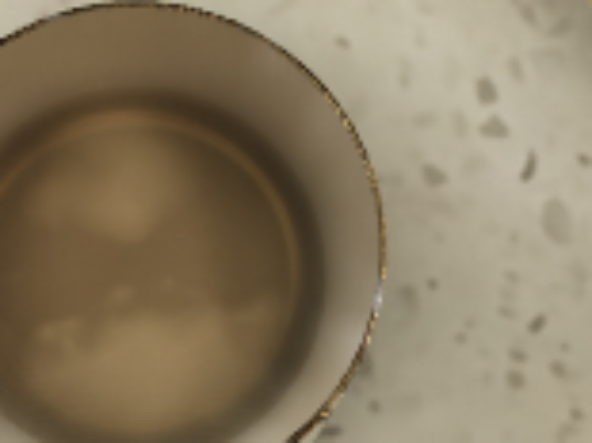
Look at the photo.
Input: the depth at the small metal measuring cup @ <78, 211>, in cm? Round it.
Output: The small metal measuring cup @ <78, 211> sits about 24cm away.
Input: Estimate how far from the lens the point at <307, 154> is. (Unit: cm) Round it.
Output: Close to 23cm.
Input: Tell me the depth offset from the point at <269, 66> to the point at <284, 21>. (Unit: cm) Round it.
Output: It's 4cm farther away.
